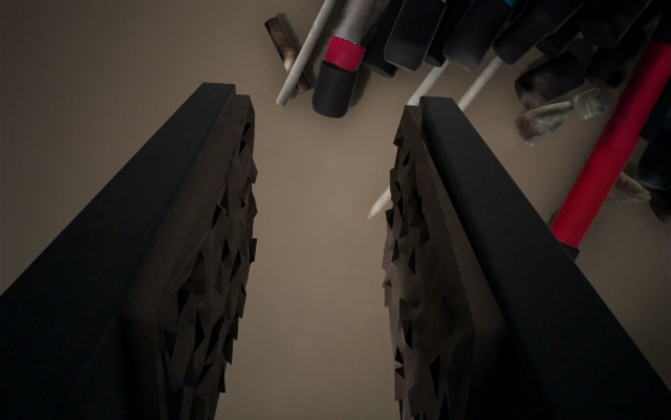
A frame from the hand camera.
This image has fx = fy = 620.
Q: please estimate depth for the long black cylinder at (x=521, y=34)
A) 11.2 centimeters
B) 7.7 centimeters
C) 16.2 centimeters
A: C
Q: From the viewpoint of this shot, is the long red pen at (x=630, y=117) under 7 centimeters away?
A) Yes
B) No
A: B
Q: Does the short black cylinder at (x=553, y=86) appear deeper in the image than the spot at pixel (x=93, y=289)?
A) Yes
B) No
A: A
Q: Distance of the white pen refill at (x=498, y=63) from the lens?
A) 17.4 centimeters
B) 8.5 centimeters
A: A
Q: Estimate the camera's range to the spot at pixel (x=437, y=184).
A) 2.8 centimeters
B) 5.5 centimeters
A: B
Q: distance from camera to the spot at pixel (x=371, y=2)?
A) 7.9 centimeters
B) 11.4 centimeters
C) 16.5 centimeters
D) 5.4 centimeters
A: C
